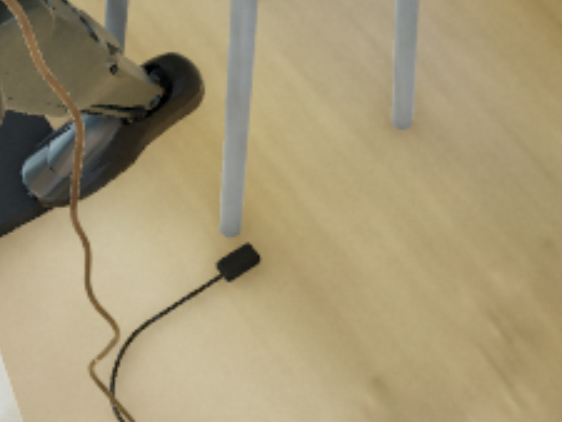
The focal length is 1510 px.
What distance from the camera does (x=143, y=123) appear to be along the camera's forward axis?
1432mm

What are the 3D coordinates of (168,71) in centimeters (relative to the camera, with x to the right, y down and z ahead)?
(-10.8, -13.4, 143.7)

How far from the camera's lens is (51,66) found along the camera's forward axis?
1199mm

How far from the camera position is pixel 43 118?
1481mm

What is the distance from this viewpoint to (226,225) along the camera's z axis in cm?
144.1

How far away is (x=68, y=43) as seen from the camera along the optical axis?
119.2 centimetres

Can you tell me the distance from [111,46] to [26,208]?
23.7cm

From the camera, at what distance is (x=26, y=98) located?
47.77 inches

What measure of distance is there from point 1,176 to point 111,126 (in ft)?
0.402

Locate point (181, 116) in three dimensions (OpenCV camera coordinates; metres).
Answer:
(-0.098, -0.093, 1.472)

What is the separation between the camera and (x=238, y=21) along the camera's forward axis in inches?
46.24

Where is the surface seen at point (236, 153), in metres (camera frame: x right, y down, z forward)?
(-0.040, -0.051, 1.333)

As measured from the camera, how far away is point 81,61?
122.7 cm

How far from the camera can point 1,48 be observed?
1.126 metres
